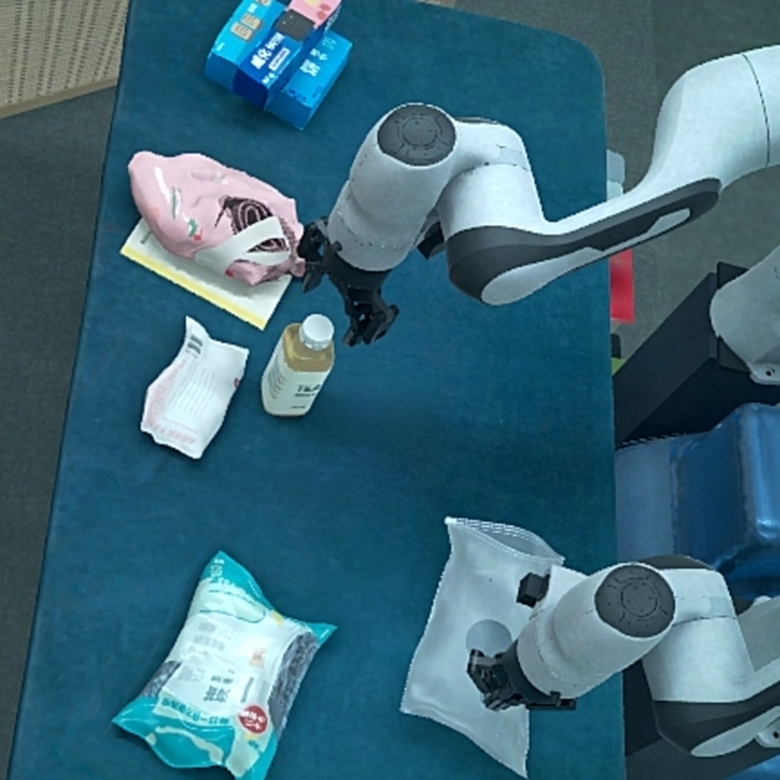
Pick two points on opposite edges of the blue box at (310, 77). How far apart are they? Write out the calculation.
Real span ≈ 14.5 cm
Endpoints: (283, 119), (339, 35)
Span in pixels = √((339 - 283)² + (119 - 35)²) = 101 px
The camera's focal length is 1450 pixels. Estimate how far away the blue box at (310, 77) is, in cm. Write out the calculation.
Distance = focal length × real span / span in pixels = 1450 × 14.5 / 101 = 208.2 cm
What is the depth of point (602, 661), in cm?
132.6
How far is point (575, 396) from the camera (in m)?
1.89
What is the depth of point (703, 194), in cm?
132.9
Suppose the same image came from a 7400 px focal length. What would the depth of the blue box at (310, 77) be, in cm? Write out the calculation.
Distance = focal length × real span / span in pixels = 7400 × 14.5 / 101 = 1062.4 cm
